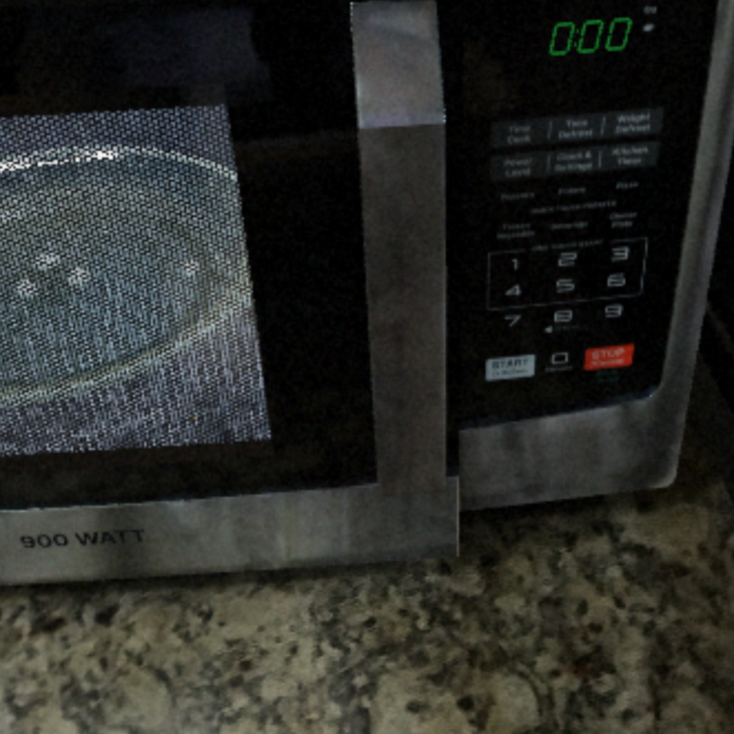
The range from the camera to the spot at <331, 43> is 12.1in.
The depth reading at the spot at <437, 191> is 11.7in.
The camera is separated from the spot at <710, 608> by 17.6in.
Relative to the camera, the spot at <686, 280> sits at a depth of 15.8in.
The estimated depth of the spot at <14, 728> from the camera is 16.5in.
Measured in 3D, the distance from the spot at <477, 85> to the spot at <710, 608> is 9.6in.
